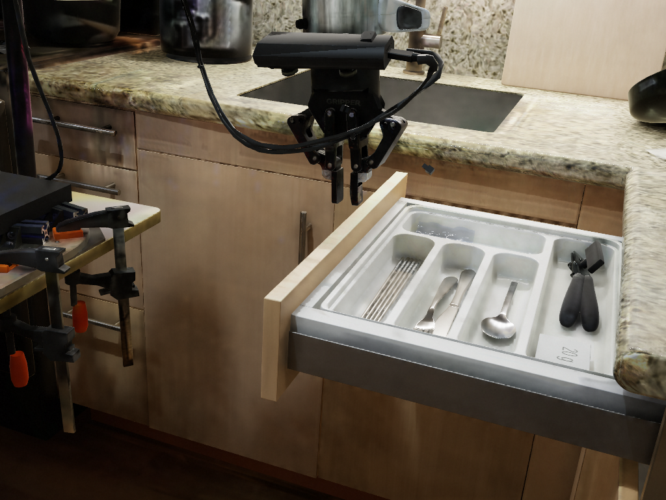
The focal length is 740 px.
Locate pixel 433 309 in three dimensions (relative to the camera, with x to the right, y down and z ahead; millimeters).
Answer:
(113, 67, 837)

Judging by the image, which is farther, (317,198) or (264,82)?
(264,82)

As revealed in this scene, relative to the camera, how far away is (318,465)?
1532 millimetres

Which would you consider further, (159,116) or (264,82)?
(264,82)

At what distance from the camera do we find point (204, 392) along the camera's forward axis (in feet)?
5.12

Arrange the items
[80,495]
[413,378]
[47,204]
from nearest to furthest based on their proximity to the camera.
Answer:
[413,378] → [47,204] → [80,495]

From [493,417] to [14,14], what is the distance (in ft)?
2.93

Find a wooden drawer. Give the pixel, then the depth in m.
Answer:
(557,416), 0.671 m

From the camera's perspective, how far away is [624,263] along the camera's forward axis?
0.77 meters

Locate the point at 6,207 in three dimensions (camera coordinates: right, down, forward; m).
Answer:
(-0.421, -0.055, 0.956)

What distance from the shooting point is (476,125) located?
1.61m

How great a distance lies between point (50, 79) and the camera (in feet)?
4.64

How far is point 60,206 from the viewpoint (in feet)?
3.37

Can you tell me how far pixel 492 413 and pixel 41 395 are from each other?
4.267ft

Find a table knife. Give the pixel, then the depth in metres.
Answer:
(465, 279), 0.930 metres

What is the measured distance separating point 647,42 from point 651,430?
43.36 inches

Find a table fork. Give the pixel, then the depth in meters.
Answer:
(424, 322), 0.824 meters

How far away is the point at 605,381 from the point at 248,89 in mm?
953

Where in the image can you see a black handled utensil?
[584,286]

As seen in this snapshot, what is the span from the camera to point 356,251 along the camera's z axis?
907mm

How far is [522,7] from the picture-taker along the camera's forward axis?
157.6 cm
